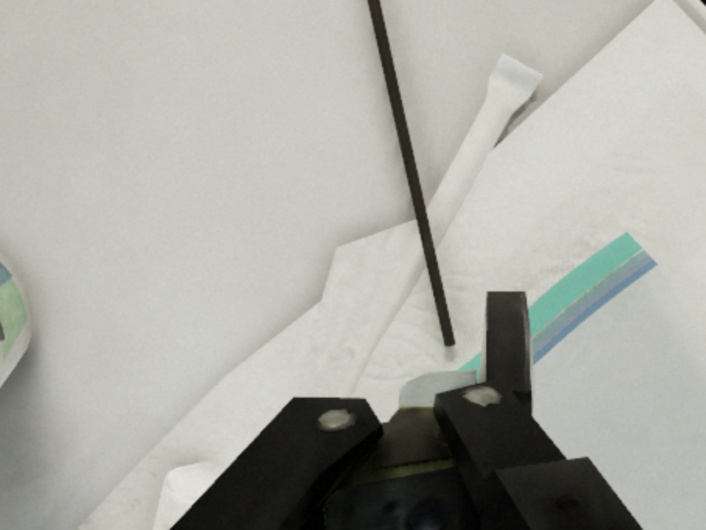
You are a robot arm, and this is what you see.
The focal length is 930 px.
### How far does the camera sit from the spot at pixel (303,395)? I need it in cm.
32.2

### Is the spot at pixel (515,136) more than 10 cm from where the picture was taken?
Yes.

### How far does the camera sit from the spot at pixel (198,476)? I need it in cm.
32.8

### Can you tell how far the dark thin stirrer at (418,197) is from the camera? I need it in cm.
29.3

